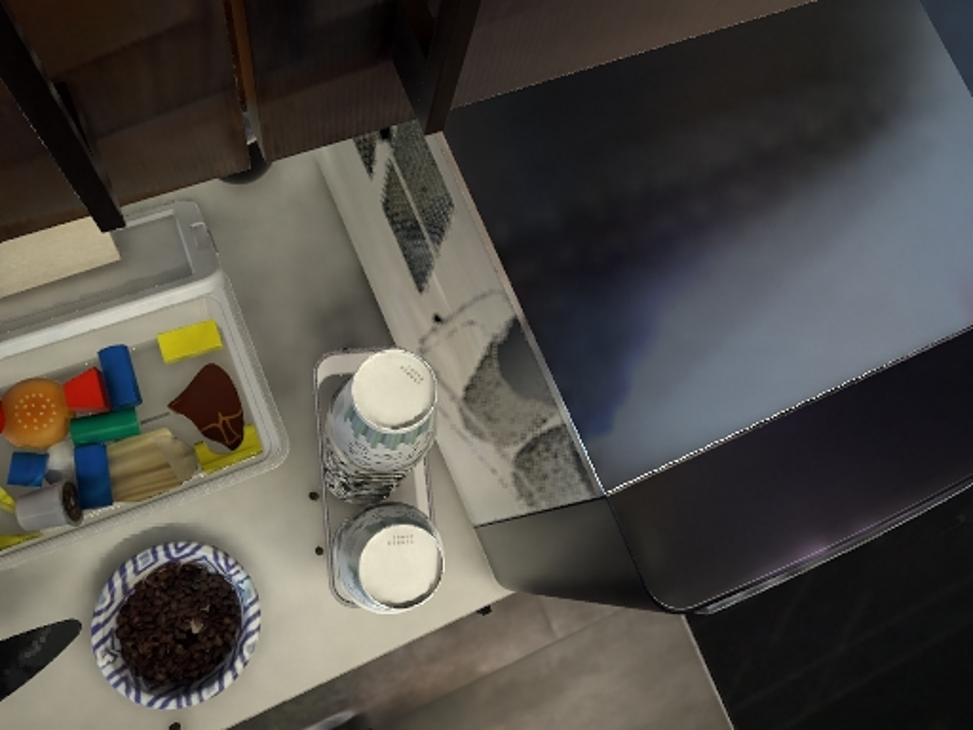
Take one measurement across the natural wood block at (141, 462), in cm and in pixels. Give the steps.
Physical size ~ 6.3 cm
Opposite edges: (136, 435), (148, 497)
Apparent size = sqrt((148 - 136)**2 + (497 - 435)**2) = 63 px
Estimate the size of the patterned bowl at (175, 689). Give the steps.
Physical size ~ 15.1 cm
Opposite edges: (91, 624), (260, 624)
Apparent size = 260 - 91 = 169 px
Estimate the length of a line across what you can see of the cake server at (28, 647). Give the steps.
Physical size ~ 3.4 cm
Opposite edges: (19, 635), (44, 667)
Apparent size = sqrt((44 - 19)**2 + (667 - 635)**2) = 41 px
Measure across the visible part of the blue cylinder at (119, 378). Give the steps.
Physical size ~ 6.3 cm
Opposite edges: (111, 346), (127, 406)
Apparent size = sqrt((127 - 111)**2 + (406 - 346)**2) = 62 px
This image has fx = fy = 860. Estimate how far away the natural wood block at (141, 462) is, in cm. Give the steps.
Distance = focal length * physical size / apparent size = 860 * 6.3 / 63 = 86.0 cm
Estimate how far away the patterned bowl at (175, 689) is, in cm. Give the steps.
Distance = focal length * physical size / apparent size = 860 * 15.1 / 169 = 76.8 cm
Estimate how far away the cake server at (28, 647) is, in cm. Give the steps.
Distance = focal length * physical size / apparent size = 860 * 3.4 / 41 = 71.3 cm
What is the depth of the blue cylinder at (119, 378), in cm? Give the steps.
Distance = focal length * physical size / apparent size = 860 * 6.3 / 62 = 87.4 cm
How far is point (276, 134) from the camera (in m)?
0.309
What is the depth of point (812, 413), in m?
0.525
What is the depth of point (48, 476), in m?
0.841
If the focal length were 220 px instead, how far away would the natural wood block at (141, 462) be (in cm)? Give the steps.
Distance = focal length * physical size / apparent size = 220 * 6.3 / 63 = 22.0 cm
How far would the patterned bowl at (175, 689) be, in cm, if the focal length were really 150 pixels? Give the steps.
Distance = focal length * physical size / apparent size = 150 * 15.1 / 169 = 13.4 cm
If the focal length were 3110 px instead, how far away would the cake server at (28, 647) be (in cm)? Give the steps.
Distance = focal length * physical size / apparent size = 3110 * 3.4 / 41 = 257.9 cm
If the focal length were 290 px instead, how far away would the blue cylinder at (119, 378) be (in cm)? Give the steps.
Distance = focal length * physical size / apparent size = 290 * 6.3 / 62 = 29.5 cm
